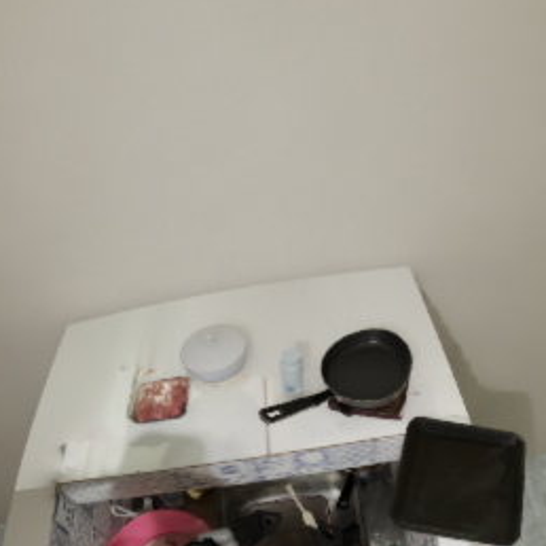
- more distant of the dark baking tray at [479, 496] / the black frying pan at [358, 360]: The black frying pan.
- the point at [487, 377] camera range: 5.3 ft.
- shallower of the point at [511, 365] and the point at [214, 288]: The point at [214, 288].
- the point at [125, 147] depth from viewpoint: 3.7 ft.
- the dark baking tray at [479, 496]–the black frying pan at [358, 360] distance: 1.3 ft.
- the point at [62, 316] camera distance: 4.6 ft.
- nearer item, the point at [343, 136] vs the point at [525, 437]: The point at [343, 136].
